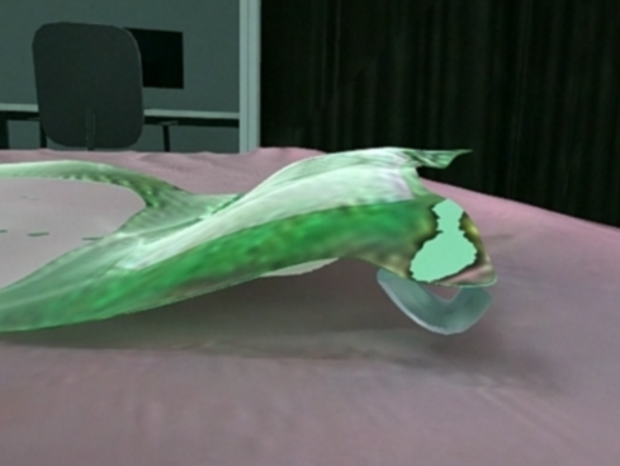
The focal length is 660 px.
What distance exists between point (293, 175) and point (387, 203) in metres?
0.046

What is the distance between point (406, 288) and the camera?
0.394ft

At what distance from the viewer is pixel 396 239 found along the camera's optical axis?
0.407 ft

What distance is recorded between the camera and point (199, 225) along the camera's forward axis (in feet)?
0.515

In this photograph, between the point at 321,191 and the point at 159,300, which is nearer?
the point at 159,300

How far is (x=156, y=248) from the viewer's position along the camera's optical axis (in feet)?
0.508

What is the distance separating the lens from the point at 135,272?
144 millimetres

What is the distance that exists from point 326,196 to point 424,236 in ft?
0.095

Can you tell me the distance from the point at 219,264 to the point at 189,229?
0.030 m

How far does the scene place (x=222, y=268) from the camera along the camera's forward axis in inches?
5.16

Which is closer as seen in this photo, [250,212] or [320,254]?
[320,254]

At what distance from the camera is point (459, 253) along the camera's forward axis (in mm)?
118

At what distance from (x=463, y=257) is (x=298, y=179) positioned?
5.9 centimetres

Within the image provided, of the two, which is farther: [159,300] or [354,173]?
[354,173]

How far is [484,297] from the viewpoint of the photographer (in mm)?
118

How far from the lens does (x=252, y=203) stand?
152 millimetres

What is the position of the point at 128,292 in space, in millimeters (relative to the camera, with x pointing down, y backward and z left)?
(12, -135, 36)

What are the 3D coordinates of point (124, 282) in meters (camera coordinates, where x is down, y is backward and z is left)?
(0.010, -0.141, 0.038)

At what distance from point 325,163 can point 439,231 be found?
68 millimetres

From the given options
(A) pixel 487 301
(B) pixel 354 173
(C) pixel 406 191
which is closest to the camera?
(A) pixel 487 301

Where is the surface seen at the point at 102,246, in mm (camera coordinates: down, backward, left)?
(4, -190, 57)

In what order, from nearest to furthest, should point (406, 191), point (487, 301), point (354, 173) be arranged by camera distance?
point (487, 301)
point (406, 191)
point (354, 173)

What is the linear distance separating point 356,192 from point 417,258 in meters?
0.029
